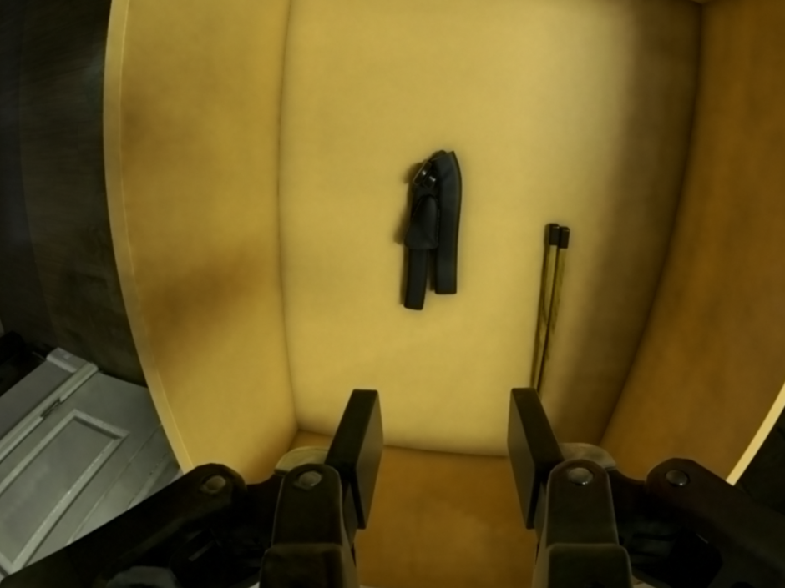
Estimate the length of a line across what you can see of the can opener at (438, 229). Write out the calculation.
True span: about 4.1 cm
Edge pixels: (407, 228), (458, 231)
Span in the image = sqrt((458 - 407)^2 + (231 - 228)^2) = 51 px
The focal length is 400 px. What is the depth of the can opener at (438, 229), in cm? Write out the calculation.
Depth = focal length * true span / span in the image = 400 * 4.1 / 51 = 32.2 cm
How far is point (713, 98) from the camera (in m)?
0.258
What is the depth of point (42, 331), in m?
1.040
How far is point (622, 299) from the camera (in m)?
0.342
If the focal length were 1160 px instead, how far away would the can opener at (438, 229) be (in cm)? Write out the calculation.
Depth = focal length * true span / span in the image = 1160 * 4.1 / 51 = 93.3 cm
